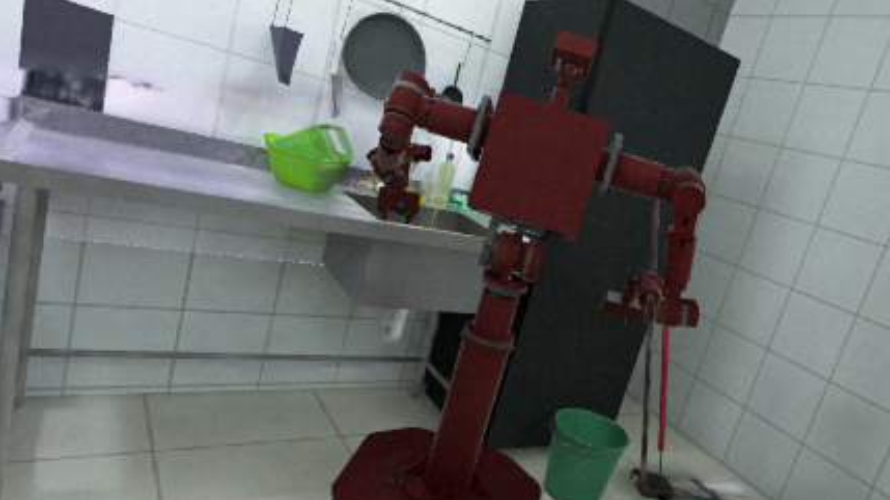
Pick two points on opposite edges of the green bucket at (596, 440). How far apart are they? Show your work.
Real span ≈ 24.0 cm
Edge pixels: (552, 445), (611, 475)
Span in pixels = sqrt((611 - 552)^2 + (475 - 445)^2) = 66 px
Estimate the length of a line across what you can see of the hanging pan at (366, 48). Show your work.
Real span ≈ 30.5 cm
Edge pixels: (347, 74), (418, 33)
Span in pixels = sqrt((418 - 347)^2 + (74 - 33)^2) = 82 px
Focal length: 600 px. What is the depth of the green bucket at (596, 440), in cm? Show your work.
Distance from the camera = focal length * real span / span in pixels = 600 * 24.0 / 66 = 218.2 cm
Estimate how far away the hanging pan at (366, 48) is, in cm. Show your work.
Distance from the camera = focal length * real span / span in pixels = 600 * 30.5 / 82 = 223.2 cm
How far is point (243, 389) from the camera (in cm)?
234.3
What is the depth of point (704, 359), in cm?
304.2
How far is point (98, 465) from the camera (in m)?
1.737
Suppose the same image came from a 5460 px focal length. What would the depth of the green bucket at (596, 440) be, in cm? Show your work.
Distance from the camera = focal length * real span / span in pixels = 5460 * 24.0 / 66 = 1985.5 cm
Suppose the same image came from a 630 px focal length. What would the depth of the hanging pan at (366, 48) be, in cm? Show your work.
Distance from the camera = focal length * real span / span in pixels = 630 * 30.5 / 82 = 234.3 cm
